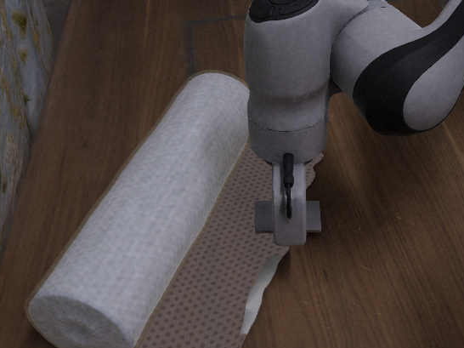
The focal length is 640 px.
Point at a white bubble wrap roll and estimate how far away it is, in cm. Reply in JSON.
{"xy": [97, 293], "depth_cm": 62.0}
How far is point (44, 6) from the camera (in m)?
1.469
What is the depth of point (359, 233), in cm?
80.1
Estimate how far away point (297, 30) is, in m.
0.600
